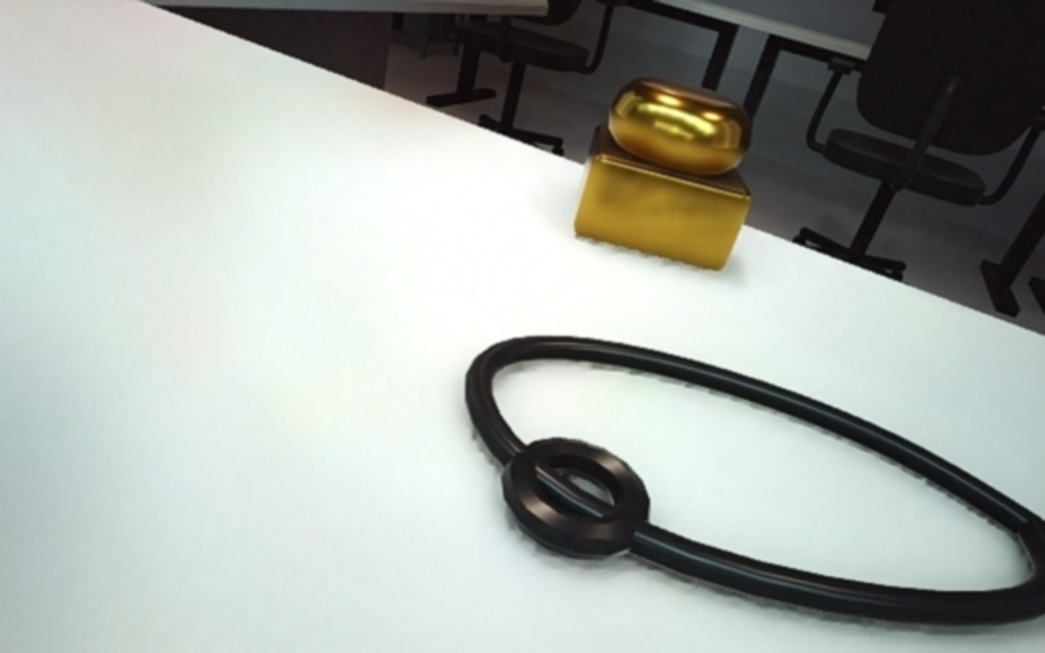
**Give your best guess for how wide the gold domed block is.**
5.0 centimetres, roughly.

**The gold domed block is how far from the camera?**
21.1 centimetres, roughly.

